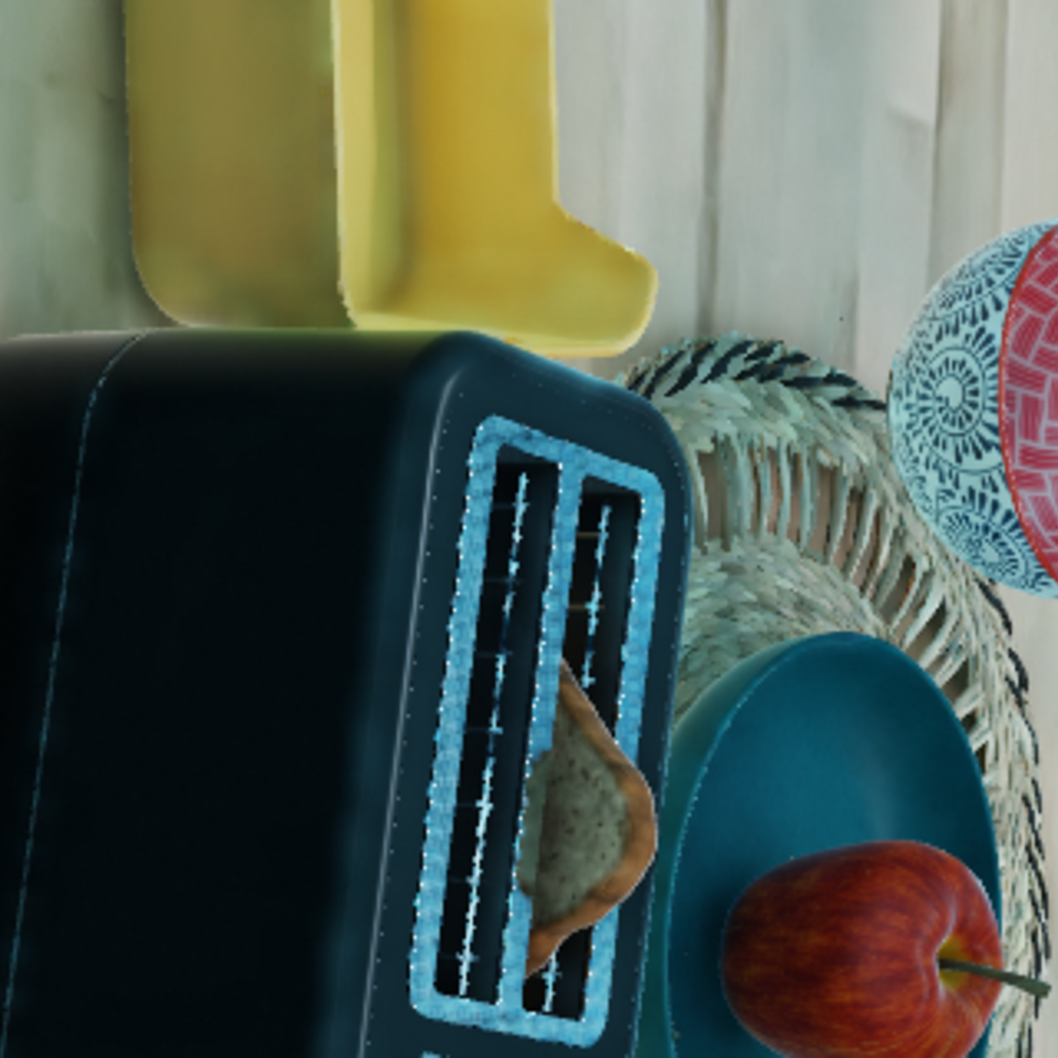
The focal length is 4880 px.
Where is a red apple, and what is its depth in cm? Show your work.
Location: (814, 980)
Endpoints: (720, 948), (1001, 948)
Apparent span = 1001 − 720 = 281 px
Real span ≈ 8.7 cm
Depth = focal length × real span / apparent span = 4880 × 8.7 / 281 = 151.1 cm
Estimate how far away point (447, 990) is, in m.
1.195
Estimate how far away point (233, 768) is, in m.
1.169
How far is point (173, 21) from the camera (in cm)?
129.8
